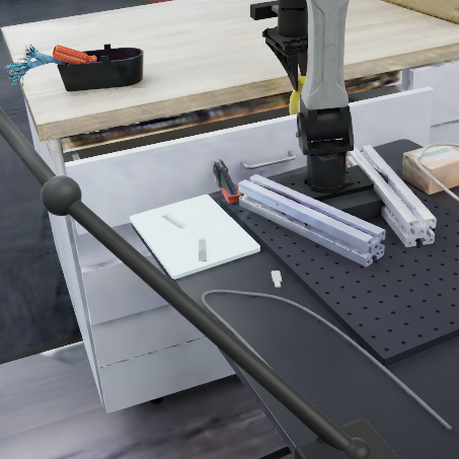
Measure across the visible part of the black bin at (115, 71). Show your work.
Actual size ≈ 17.2 cm
Edges: (58, 70), (143, 62)
Apparent size = √((143 - 58)² + (70 - 62)²) = 85 px
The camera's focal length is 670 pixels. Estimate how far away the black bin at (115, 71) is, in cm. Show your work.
Depth = focal length · actual size / apparent size = 670 · 17.2 / 85 = 135.6 cm
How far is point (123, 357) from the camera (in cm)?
152.0
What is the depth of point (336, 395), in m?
0.778
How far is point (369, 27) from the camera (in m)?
1.633
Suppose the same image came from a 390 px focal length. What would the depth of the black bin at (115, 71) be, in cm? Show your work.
Depth = focal length · actual size / apparent size = 390 · 17.2 / 85 = 78.9 cm
